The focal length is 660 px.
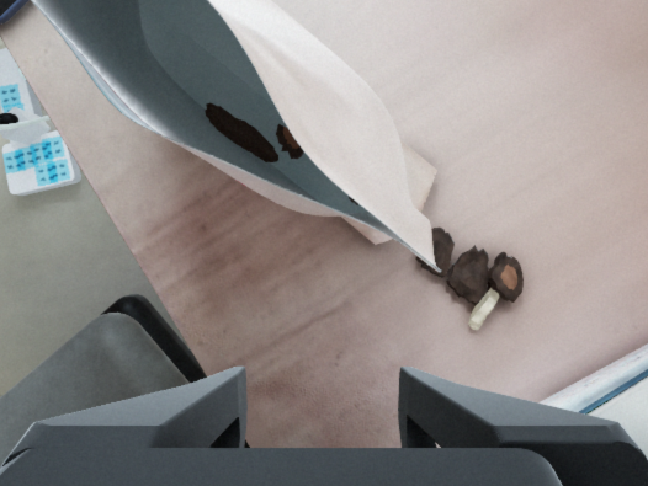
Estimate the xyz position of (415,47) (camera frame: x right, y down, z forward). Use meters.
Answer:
(0.053, -0.114, 0.387)

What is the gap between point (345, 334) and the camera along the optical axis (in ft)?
1.28

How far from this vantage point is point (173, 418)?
0.309 feet

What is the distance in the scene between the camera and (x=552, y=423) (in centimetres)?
9.0

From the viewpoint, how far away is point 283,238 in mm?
390

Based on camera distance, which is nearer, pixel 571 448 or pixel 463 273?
pixel 571 448

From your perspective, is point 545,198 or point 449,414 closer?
point 449,414

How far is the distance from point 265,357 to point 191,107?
0.15 metres

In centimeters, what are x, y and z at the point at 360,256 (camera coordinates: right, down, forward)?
(2.1, 0.8, 39.0)

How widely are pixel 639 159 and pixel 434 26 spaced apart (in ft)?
0.47

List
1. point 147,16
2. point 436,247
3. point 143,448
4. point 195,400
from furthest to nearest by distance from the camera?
point 436,247 > point 147,16 > point 195,400 > point 143,448

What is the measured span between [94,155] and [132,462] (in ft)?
1.10

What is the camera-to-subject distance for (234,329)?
39.1 cm

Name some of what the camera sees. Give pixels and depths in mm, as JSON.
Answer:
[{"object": "white charging cable", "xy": [19, 124], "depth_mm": 610}, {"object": "power strip", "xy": [32, 172], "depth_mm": 949}]

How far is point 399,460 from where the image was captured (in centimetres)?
8.2

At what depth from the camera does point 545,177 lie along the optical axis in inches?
15.29

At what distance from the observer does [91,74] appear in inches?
6.53

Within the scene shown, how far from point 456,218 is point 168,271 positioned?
17.2 cm
